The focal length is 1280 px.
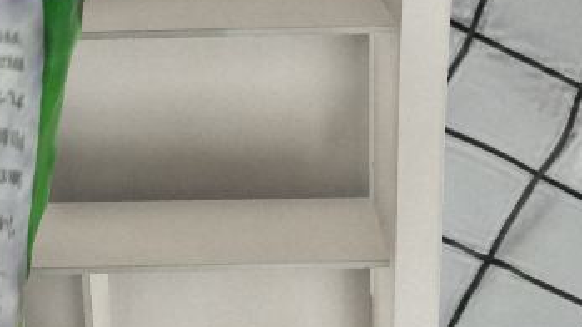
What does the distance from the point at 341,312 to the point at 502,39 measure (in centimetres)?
20.3

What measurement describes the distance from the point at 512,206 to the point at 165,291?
0.759 feet

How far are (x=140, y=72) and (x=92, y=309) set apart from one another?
5.0 cm

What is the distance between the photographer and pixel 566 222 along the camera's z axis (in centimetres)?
47.9

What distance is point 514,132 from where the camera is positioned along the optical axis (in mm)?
466

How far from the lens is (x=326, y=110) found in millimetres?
263

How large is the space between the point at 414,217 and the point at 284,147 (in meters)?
0.046

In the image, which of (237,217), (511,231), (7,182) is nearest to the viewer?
(7,182)

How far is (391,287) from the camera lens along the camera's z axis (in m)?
0.237

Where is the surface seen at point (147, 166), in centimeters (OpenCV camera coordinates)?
(-3.0, 0.1, 26.5)

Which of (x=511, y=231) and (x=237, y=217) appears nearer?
(x=237, y=217)

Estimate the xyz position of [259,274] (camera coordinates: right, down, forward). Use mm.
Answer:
(-7, 24, 274)

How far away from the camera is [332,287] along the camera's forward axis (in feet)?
0.906

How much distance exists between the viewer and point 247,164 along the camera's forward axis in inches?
10.47

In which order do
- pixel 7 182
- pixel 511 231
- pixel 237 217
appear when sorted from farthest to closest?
pixel 511 231
pixel 237 217
pixel 7 182

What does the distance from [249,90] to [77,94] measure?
0.116 feet

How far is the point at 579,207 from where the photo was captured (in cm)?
47.6

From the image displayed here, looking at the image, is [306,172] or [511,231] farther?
[511,231]

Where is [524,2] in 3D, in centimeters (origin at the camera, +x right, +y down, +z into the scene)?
(8.3, -5.7, 45.5)

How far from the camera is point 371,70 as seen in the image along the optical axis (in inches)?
10.20

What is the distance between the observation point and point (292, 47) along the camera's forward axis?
0.848 ft
